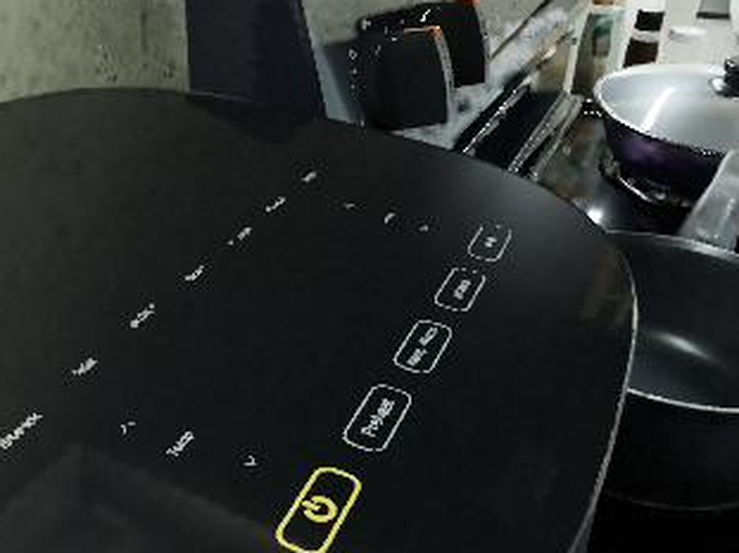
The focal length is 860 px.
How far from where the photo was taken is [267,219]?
0.905 feet

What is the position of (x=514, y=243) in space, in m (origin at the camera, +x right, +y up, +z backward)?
(0.045, 0.011, -0.281)

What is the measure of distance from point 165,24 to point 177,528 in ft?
1.294

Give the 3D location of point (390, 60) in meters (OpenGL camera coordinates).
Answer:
(0.009, 0.110, -0.446)

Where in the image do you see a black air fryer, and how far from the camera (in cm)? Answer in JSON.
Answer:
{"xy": [390, 383], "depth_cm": 21.2}

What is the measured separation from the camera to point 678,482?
470 millimetres

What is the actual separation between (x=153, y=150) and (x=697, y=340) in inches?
17.40

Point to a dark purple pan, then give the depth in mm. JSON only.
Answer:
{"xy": [664, 164], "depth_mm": 836}

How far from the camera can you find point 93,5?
1.426 ft

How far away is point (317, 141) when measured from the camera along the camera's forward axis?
0.332m

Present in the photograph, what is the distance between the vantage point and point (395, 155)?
12.95 inches

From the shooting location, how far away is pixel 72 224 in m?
0.260

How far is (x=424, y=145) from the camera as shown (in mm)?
339

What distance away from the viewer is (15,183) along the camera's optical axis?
0.278 meters

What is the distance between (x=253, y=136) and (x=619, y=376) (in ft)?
0.557
